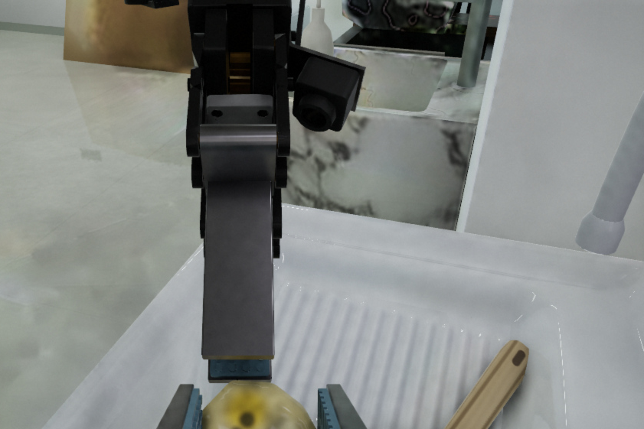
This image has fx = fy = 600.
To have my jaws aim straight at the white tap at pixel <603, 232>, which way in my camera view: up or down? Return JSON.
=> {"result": "up"}
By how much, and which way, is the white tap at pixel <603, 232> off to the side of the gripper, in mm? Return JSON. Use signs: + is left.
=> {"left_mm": -204}
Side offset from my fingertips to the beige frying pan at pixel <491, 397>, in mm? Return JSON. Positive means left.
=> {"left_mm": -216}
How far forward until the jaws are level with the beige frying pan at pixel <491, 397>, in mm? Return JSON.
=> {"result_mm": 330}
